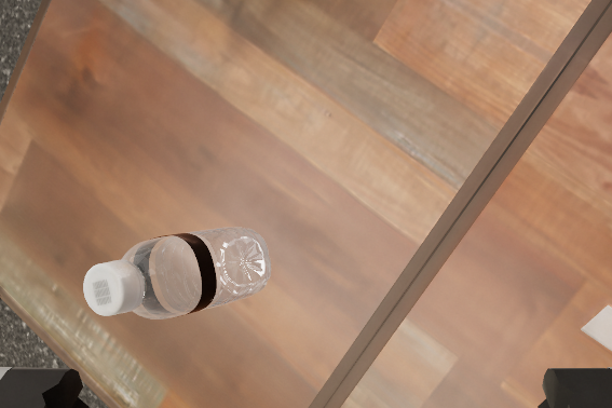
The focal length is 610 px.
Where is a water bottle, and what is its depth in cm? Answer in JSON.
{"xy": [192, 257], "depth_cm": 41.2}
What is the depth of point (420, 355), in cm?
46.2
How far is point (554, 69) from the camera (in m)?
0.407
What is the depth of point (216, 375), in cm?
53.7
